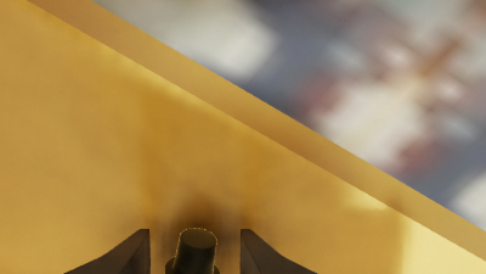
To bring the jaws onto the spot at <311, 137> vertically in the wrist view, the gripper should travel 3.1 cm up.
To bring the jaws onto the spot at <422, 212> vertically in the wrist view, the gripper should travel 0.8 cm up.
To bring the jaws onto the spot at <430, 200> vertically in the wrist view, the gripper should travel 0.7 cm up.
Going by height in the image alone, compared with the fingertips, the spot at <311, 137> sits higher.
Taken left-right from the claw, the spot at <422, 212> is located 6.5 cm right.
